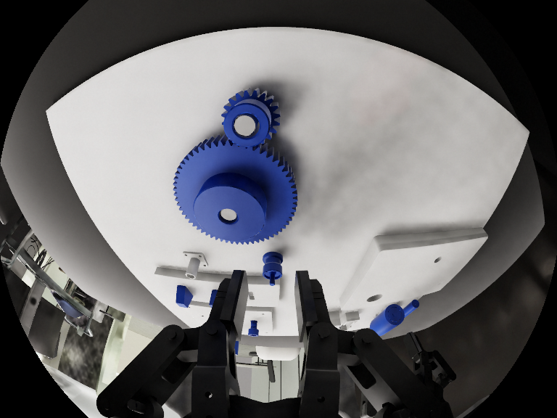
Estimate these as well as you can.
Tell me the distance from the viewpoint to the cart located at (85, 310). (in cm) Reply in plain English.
I'd estimate 68.1 centimeters.
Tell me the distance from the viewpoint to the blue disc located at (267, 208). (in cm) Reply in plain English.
I'd estimate 9.5 centimeters.
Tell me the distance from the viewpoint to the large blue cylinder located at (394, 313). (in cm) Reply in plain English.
I'd estimate 20.8 centimeters.
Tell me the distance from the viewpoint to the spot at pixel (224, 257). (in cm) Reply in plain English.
I'd estimate 13.7 centimeters.
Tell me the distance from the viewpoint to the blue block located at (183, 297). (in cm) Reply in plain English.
I'd estimate 15.0 centimeters.
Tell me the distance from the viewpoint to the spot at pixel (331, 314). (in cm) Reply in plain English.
I'd estimate 21.1 centimeters.
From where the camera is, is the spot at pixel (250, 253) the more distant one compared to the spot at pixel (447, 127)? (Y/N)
Y
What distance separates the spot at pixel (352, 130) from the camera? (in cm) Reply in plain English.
7.8 centimeters or so.
